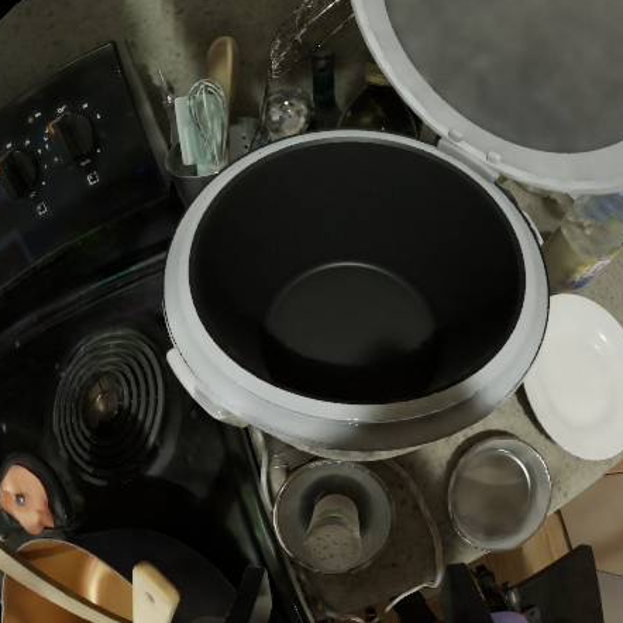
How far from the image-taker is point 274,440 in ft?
1.150

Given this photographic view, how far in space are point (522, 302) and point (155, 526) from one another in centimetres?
39.1

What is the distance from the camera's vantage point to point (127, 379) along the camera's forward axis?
1.175ft

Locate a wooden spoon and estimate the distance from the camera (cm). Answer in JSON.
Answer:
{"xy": [224, 65], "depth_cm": 26.9}

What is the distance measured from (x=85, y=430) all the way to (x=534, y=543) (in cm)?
144.4

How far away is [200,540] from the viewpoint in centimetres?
26.6

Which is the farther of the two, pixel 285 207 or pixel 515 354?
pixel 285 207

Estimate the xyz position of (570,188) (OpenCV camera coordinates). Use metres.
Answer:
(0.176, -0.095, 0.173)

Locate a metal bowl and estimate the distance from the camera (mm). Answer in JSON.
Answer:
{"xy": [486, 475], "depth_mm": 304}

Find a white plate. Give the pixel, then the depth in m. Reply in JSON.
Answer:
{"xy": [605, 368], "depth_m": 0.340}

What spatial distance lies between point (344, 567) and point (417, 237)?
0.308 m

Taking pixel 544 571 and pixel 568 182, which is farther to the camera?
pixel 544 571

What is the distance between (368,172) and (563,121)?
173 millimetres

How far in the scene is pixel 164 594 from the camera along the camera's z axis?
0.102 metres

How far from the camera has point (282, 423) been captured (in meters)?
0.157

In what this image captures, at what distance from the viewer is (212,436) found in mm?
319

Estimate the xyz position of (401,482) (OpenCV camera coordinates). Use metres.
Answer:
(0.095, 0.184, 0.315)

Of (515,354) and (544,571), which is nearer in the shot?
(515,354)

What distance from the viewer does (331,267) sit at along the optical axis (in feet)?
1.293

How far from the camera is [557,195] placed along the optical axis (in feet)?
1.704
